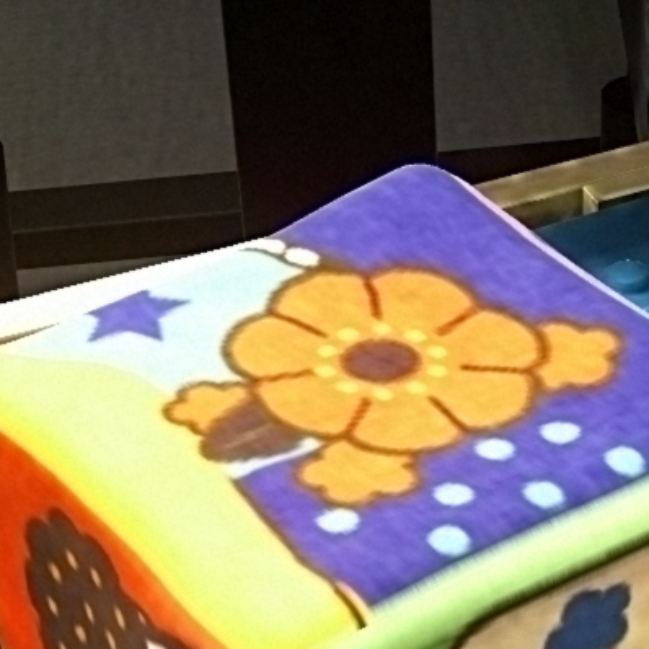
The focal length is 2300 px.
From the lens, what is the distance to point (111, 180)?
192.7 cm

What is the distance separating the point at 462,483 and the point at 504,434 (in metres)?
0.01

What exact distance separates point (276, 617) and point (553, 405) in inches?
1.96

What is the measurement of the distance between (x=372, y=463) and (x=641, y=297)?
0.09m

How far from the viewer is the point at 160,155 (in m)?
1.96

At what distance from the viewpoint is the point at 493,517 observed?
0.26m

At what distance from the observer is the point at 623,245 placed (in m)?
0.35

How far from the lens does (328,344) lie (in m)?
0.29

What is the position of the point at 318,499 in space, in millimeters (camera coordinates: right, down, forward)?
(-1, 20, 260)

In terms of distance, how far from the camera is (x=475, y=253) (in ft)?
0.99

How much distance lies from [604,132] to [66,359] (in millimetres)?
372

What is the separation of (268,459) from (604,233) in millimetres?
103

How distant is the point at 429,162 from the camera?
0.68 m

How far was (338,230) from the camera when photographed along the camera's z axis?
305 millimetres

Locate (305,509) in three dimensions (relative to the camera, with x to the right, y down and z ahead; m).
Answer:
(-0.002, 0.021, 0.258)

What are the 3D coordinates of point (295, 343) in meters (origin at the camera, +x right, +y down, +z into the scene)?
(-0.004, 0.002, 0.288)

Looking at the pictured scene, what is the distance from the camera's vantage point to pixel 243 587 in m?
0.25
